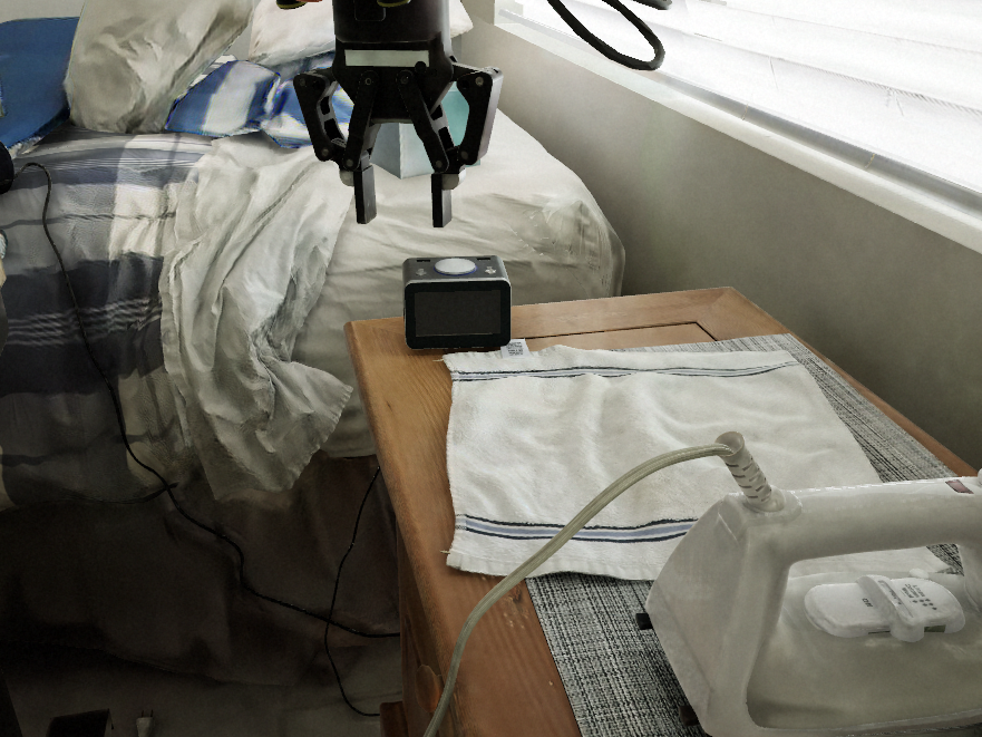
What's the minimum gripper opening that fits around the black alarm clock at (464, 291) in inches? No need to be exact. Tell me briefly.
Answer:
For the black alarm clock at (464, 291), the width is 4 inches.
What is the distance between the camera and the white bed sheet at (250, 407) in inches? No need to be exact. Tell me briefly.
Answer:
Along the camera's viewing axis, the white bed sheet at (250, 407) is 43 inches out.
